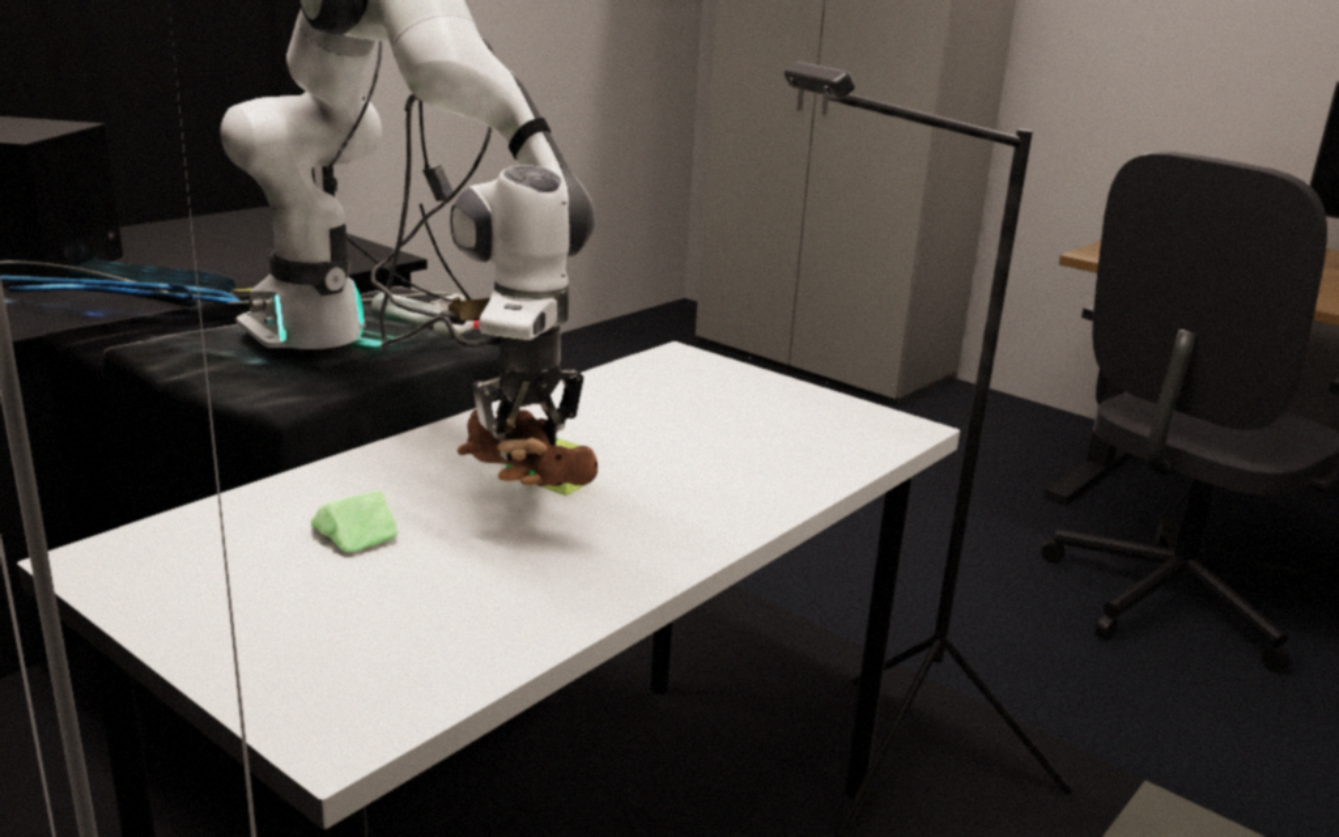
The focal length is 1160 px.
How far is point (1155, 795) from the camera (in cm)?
221.7
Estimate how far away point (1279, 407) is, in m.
2.372
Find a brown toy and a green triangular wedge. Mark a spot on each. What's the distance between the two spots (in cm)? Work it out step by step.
Brown toy: at (581, 464), depth ≈ 141.6 cm
Green triangular wedge: at (364, 509), depth ≈ 144.6 cm
Gap in the image plane ≈ 27.8 cm
Depth gap = 144.6 - 141.6 = 3.0 cm
Total distance = √(gap in the image plane² + depth gap²) = √(27.8² + 3.0²) = 28.0 cm
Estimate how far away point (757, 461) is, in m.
1.750
